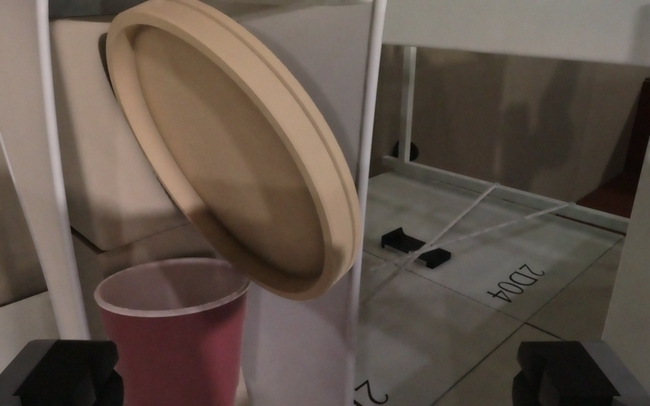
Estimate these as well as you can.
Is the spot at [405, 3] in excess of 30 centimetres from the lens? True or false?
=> false
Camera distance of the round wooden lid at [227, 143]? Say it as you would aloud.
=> twenty-five centimetres
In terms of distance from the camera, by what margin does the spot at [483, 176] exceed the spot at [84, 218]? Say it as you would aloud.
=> one hundred thirty-four centimetres
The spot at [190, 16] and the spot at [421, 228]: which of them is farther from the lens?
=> the spot at [421, 228]
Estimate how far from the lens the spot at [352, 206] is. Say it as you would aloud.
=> twenty-one centimetres
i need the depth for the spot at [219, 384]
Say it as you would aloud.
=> twenty-eight centimetres
